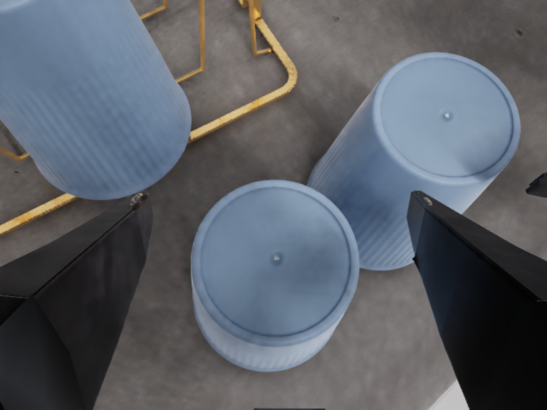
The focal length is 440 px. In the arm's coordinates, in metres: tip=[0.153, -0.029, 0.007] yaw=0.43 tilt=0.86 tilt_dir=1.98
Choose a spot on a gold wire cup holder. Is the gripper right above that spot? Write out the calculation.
Gold wire cup holder: at (256, 16)
Spot straight below the gripper: (278, 225)
Offset right in the picture ≈ -0.012 m
Offset up in the picture ≈ 0.169 m
Picture right, in the arm's axes = (cos(yaw), sin(yaw)) = (cos(0.43), sin(0.43)) = (0.909, 0.417)
Picture up, in the arm's axes = (-sin(yaw), cos(yaw)) = (-0.417, 0.909)
Move = offset right × picture right + offset up × picture up = -0.012 × (0.909, 0.417) + 0.169 × (-0.417, 0.909) = (-0.081, 0.149) m
New position = tip + move = (0.153, -0.029) + (-0.081, 0.149) = (0.072, 0.120) m
Length of the move = √((-0.081)² + 0.149²) = 0.170 m
Lined up (within 0.02 m)? 0.170 ≥ 0.02, so no
